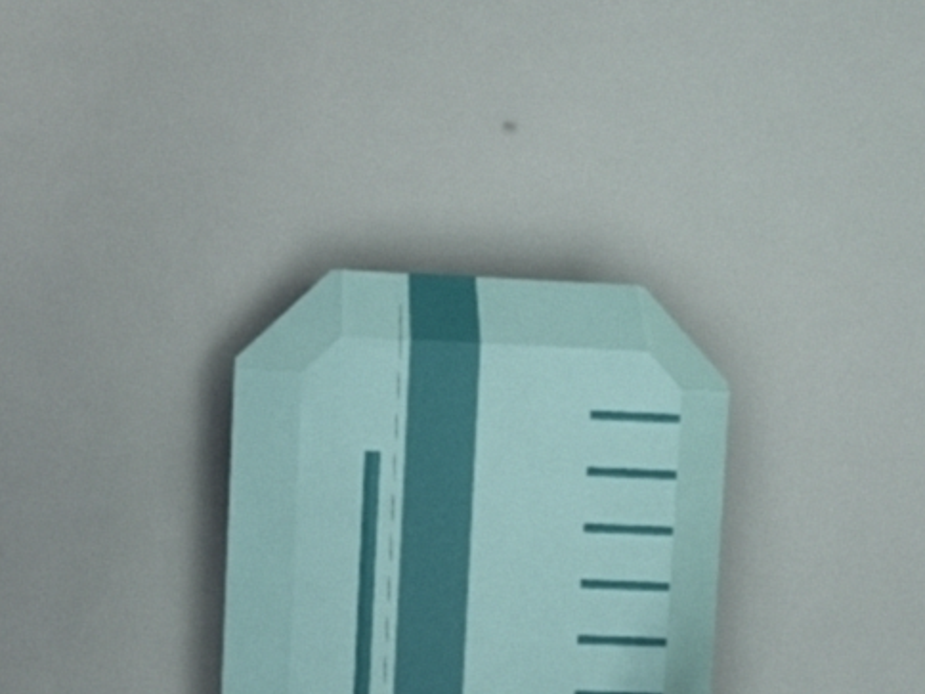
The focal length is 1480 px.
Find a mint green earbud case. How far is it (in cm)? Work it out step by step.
Pixel: (478, 566)
Opposite edges: (227, 556), (718, 576)
Span in pixels = sqrt((718 - 227)^2 + (576 - 556)^2) = 491 px
Physical span ≈ 4.5 cm
Distance from the camera = focal length * physical span / span in pixels = 1480 * 4.5 / 491 = 13.6 cm
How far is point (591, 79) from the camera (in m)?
0.151
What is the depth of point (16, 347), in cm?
14.8
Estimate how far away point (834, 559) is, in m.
0.156
